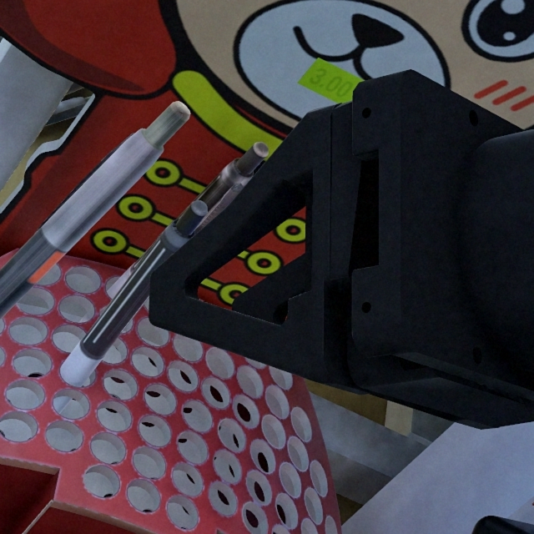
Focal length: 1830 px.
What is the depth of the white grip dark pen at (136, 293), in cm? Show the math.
Physical span ≈ 1.0 cm
Edges: (123, 283), (146, 300)
Span in the image = √((146 − 123)² + (300 − 283)²) = 29 px
Distance = focal length × physical span / span in the image = 1830 × 1.0 / 29 = 63.1 cm
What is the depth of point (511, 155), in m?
0.418
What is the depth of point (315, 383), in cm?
98.3
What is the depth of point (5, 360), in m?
0.680
